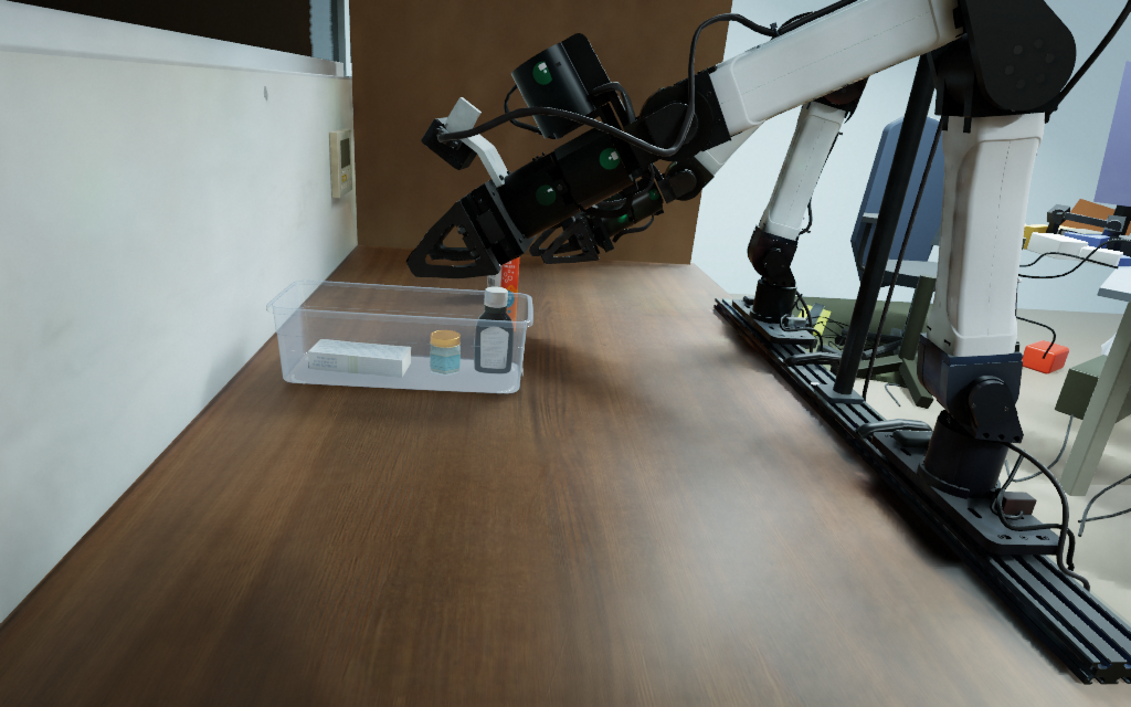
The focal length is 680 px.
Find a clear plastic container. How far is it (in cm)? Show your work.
Position in the image: (439, 323)
Edges: (276, 330), (524, 342)
Span in pixels = √((524 - 276)² + (342 - 330)²) = 248 px
Real span ≈ 29.5 cm
Distance from the camera = focal length · real span / span in pixels = 680 · 29.5 / 248 = 80.9 cm
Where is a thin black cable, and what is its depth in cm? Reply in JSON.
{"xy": [911, 218], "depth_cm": 79.2}
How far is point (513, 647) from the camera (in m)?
0.473
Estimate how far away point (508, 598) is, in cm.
52.0
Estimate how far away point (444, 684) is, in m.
0.440
